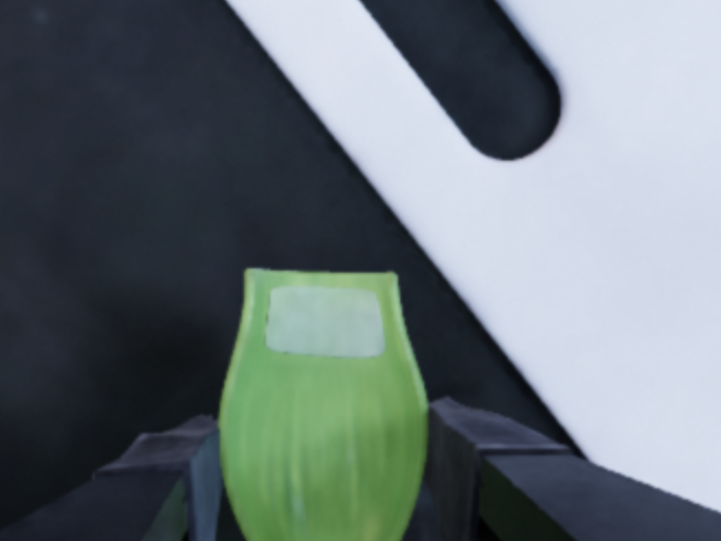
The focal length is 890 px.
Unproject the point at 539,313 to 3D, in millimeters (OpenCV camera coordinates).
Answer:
(37, 9, 192)

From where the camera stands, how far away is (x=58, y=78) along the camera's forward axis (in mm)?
185

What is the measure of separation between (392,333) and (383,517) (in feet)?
0.104

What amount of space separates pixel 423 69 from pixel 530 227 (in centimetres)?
4.0

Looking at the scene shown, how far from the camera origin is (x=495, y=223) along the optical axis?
18.9 centimetres

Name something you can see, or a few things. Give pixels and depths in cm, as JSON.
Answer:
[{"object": "green leaf", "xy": [348, 480], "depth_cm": 14.9}]

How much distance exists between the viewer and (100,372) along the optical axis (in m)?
0.192

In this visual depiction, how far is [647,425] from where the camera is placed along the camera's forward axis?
196 mm

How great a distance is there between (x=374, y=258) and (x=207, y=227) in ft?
0.120

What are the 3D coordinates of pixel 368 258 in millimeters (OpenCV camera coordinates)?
(1, -2, 193)

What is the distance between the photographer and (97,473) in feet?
0.374

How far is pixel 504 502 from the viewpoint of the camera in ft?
0.368

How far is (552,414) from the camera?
19.7 centimetres

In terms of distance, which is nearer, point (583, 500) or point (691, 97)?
point (583, 500)

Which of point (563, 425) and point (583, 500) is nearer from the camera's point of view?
point (583, 500)

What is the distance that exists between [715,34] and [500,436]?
10.7 centimetres

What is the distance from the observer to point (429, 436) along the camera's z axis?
0.465 feet
